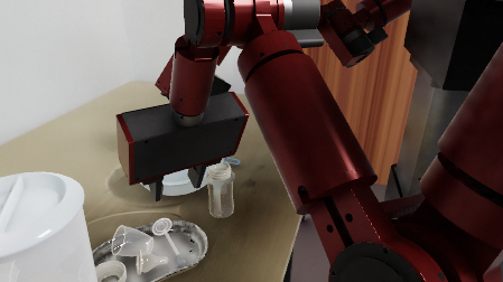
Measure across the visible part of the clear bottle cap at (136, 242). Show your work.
Real size ≈ 6.2 cm
Opposite edges: (113, 239), (153, 245)
Size in the image = √((153 - 113)² + (245 - 239)²) = 40 px
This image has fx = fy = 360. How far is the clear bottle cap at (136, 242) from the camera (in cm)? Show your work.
Depth = focal length · real size / size in the image = 360 · 6.2 / 40 = 55.8 cm
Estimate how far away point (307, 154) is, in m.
0.248
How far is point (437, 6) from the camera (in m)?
0.522
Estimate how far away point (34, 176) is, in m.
0.394
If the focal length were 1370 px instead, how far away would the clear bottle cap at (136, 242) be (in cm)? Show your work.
Depth = focal length · real size / size in the image = 1370 · 6.2 / 40 = 212.3 cm
